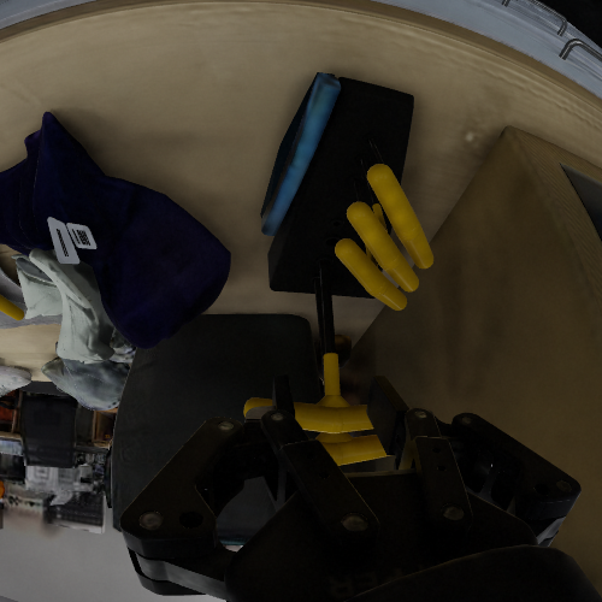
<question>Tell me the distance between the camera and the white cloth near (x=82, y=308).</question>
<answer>About 24.3 centimetres.</answer>
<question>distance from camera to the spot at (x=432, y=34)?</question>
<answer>About 16.8 centimetres.</answer>
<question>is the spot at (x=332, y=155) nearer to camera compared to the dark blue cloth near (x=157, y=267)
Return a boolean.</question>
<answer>True</answer>
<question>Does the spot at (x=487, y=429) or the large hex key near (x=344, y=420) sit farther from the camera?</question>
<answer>The large hex key near (x=344, y=420).</answer>
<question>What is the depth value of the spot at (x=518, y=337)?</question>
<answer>About 21.6 centimetres.</answer>
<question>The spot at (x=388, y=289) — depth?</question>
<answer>About 19.8 centimetres.</answer>
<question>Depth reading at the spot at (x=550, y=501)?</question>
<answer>About 7.8 centimetres.</answer>
